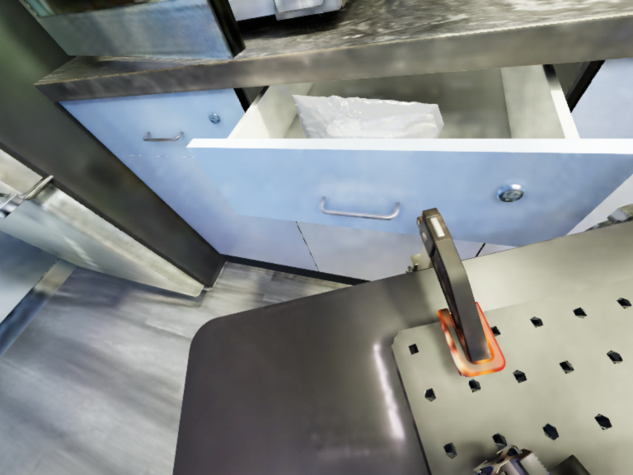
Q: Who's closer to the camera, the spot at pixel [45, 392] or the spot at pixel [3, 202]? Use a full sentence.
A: In the comparison between the spot at pixel [45, 392] and the spot at pixel [3, 202], the closer to the camera is the spot at pixel [3, 202].
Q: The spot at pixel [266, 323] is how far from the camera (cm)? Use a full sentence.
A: From the viewpoint of this photo, the spot at pixel [266, 323] is 20.4 cm away.
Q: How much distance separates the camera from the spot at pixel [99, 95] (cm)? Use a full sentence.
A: The depth at the spot at pixel [99, 95] is 52.2 cm.
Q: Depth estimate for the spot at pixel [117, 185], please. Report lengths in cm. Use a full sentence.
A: The photo places the spot at pixel [117, 185] at a depth of 73.9 cm.
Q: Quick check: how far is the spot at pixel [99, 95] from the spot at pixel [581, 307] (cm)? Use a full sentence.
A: Between the spot at pixel [99, 95] and the spot at pixel [581, 307], the distance is 79.1 cm.
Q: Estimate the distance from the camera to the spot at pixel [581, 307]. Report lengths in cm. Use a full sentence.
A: The z-distance from the camera to the spot at pixel [581, 307] is 15.2 cm.
